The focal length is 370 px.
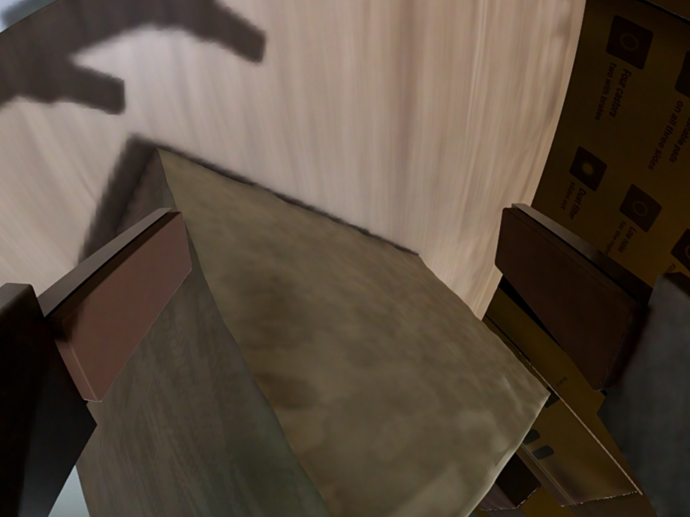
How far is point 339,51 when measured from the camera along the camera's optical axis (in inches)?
7.05

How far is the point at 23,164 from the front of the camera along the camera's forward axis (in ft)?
0.390

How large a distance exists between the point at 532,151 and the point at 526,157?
0.012m

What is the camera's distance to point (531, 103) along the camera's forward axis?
0.317 metres

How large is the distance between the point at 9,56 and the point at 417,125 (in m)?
0.251

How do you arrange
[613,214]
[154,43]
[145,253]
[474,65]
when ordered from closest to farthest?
1. [145,253]
2. [154,43]
3. [474,65]
4. [613,214]

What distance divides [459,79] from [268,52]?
0.504 ft

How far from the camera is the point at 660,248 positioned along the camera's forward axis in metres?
0.431

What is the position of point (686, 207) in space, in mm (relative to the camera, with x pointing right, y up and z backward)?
(494, 69, -363)

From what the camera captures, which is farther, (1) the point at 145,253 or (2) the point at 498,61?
(2) the point at 498,61

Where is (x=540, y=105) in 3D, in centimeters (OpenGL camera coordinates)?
(21.1, 16.2, -33.0)

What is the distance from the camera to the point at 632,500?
674 millimetres

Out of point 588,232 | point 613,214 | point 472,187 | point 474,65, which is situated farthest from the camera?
point 588,232

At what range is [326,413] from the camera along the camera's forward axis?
0.091 metres

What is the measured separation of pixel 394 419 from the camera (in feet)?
0.347

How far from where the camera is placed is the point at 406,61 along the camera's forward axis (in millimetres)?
207

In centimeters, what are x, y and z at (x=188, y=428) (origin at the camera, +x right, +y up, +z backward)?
(-4.8, -5.3, -9.8)

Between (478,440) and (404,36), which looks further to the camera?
(404,36)

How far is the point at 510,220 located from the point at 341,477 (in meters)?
0.069

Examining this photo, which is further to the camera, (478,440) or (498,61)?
(498,61)

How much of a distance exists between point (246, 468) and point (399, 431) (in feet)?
0.153

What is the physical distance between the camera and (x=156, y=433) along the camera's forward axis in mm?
110

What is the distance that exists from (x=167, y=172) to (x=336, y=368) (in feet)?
0.355
